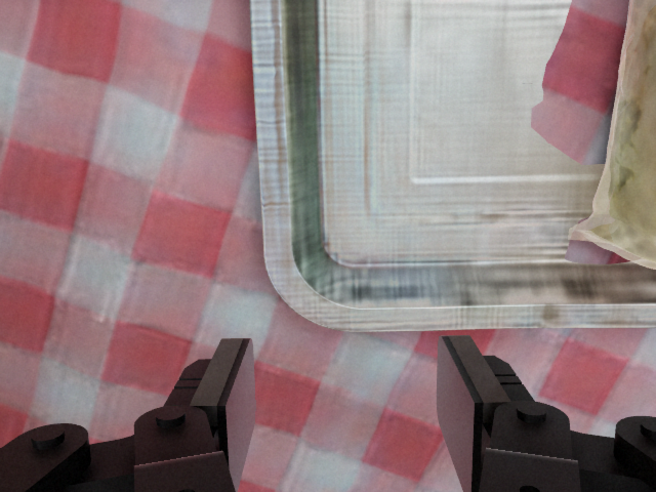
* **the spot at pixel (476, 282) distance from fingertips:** 13.0 cm.
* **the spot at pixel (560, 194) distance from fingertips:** 15.0 cm.
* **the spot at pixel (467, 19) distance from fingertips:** 15.2 cm.
